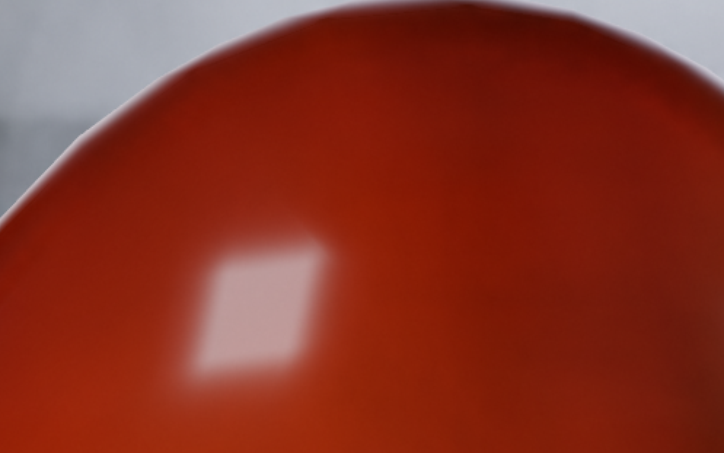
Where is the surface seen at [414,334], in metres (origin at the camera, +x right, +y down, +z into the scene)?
(0.002, 0.003, 0.052)

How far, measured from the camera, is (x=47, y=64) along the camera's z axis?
7.46 inches

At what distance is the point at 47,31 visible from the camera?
7.47 inches

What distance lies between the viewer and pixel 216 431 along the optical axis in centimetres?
5.2

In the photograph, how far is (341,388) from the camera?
0.052 meters

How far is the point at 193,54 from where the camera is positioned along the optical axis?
189 millimetres

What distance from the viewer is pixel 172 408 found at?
5.3cm

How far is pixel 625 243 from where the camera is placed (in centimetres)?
5.2

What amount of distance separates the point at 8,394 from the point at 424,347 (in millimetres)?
13

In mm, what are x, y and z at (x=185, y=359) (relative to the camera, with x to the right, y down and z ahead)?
(-5, 4, 53)

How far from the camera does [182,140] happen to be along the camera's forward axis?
52mm

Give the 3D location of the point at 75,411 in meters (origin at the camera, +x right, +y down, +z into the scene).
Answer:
(-0.009, 0.006, 0.053)

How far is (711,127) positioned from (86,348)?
20 millimetres

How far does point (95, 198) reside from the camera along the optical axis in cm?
5.3
